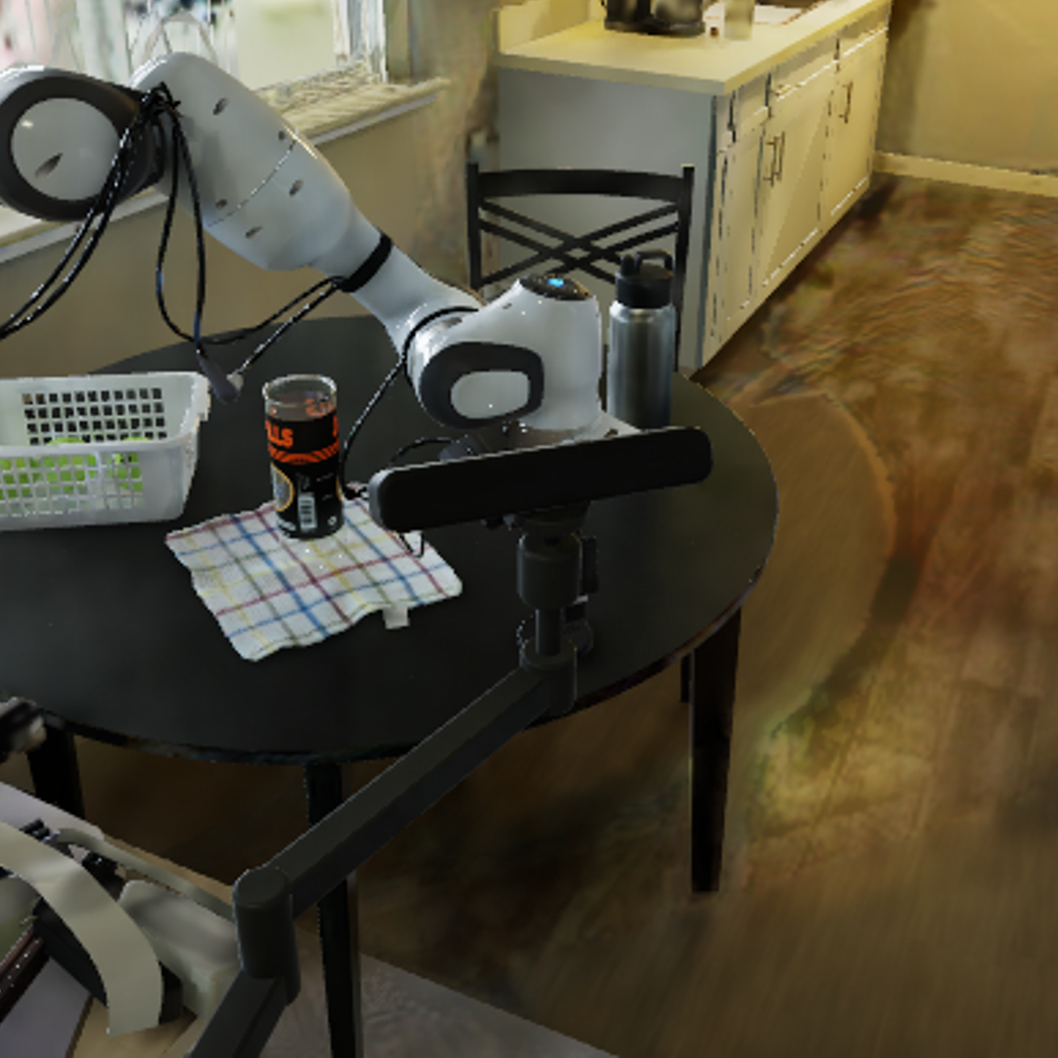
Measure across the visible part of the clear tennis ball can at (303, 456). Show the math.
Real size ≈ 21.8 cm
Endpoints: (298, 375), (312, 570)
Apparent size = √((312 − 298)² + (570 − 375)²) = 196 px
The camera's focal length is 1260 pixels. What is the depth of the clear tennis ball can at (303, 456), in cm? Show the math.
Depth = focal length × real size ÷ apparent size = 1260 × 21.8 ÷ 196 = 140.1 cm
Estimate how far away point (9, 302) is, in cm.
205.4
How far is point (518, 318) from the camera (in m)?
1.128
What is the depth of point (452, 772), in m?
0.609
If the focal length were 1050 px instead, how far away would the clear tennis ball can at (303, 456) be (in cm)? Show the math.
Depth = focal length × real size ÷ apparent size = 1050 × 21.8 ÷ 196 = 116.8 cm
